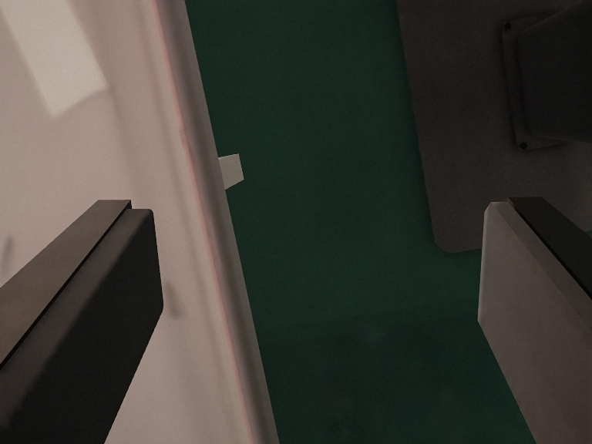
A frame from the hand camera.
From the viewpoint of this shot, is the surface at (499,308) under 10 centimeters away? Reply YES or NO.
YES
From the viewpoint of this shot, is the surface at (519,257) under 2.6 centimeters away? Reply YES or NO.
NO
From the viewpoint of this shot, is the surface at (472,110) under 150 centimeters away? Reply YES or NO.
YES
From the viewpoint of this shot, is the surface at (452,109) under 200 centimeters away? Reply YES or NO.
YES
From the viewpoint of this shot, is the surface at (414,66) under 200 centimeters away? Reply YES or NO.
YES
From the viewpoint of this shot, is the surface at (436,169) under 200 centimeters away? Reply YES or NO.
YES
